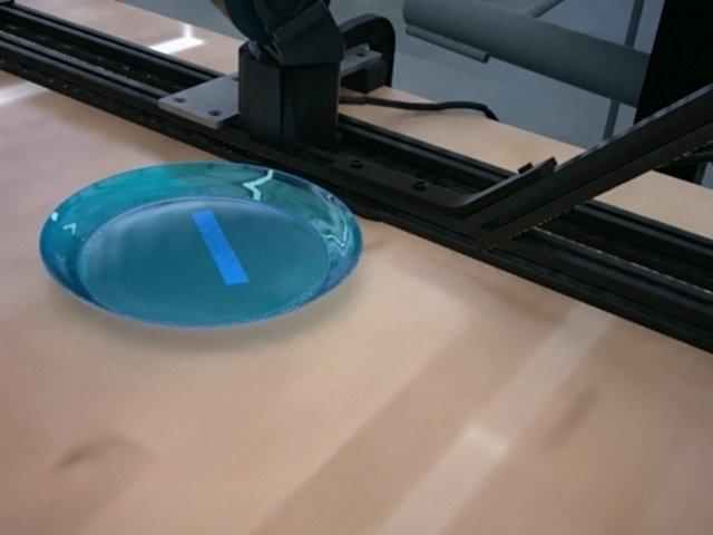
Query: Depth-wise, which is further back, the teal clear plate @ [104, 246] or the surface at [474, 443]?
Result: The teal clear plate @ [104, 246].
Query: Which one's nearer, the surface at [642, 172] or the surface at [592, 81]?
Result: The surface at [642, 172].
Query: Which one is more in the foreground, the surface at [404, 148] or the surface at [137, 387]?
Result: The surface at [137, 387].
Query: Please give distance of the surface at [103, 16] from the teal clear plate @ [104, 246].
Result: 40.0 centimetres.
